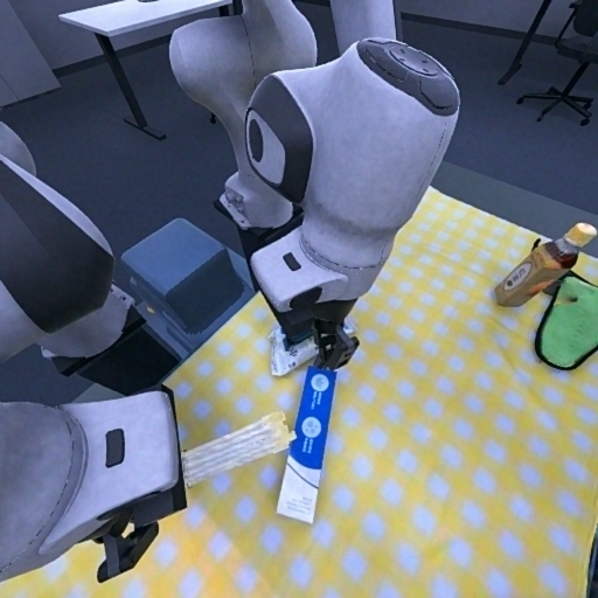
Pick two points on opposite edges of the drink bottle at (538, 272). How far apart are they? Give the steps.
True size ≈ 6.8 cm
Endpoints: (526, 256), (548, 284)
Size in pixels = sqrt((548 - 526)^2 + (284 - 256)^2) = 36 px
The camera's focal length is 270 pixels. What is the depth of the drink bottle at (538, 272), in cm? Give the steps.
Depth = focal length * true size / size in pixels = 270 * 6.8 / 36 = 51.0 cm
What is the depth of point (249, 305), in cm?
61.0
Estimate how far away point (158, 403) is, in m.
0.194
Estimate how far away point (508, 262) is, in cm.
66.5
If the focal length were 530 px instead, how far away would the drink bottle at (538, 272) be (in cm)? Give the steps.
Depth = focal length * true size / size in pixels = 530 * 6.8 / 36 = 100.1 cm
